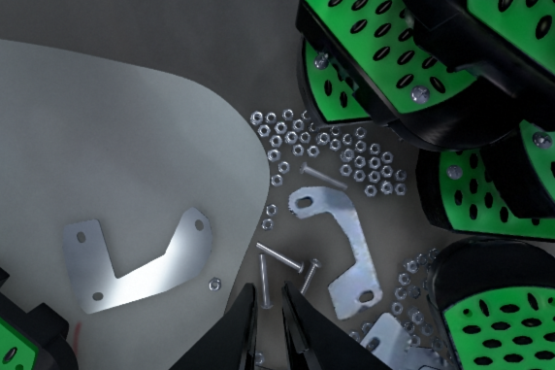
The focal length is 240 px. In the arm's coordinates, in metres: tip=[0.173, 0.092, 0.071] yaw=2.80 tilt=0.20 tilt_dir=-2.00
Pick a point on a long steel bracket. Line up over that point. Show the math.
Long steel bracket: pixel (367, 282)
Where the gripper would land: (267, 276)
Gap right in the picture ~ 0.061 m
Gap up in the picture ~ -0.003 m
Picture right, in the arm's axes = (cos(yaw), sin(yaw)) = (cos(2.80), sin(2.80)) = (-0.942, 0.335)
Picture up, in the arm's axes = (-sin(yaw), cos(yaw)) = (-0.335, -0.942)
Move = gap right * picture right + gap up * picture up = 0.061 * (-0.942, 0.335) + (-0.003) * (-0.335, -0.942) = (-0.056, 0.023) m
Target = tip + move = (0.173, 0.092) + (-0.056, 0.023) = (0.117, 0.115) m
Length of the move = sqrt((-0.056)**2 + 0.023**2) = 0.061 m
Already lined up (within 0.02 m)? 0.061 >= 0.02, so no
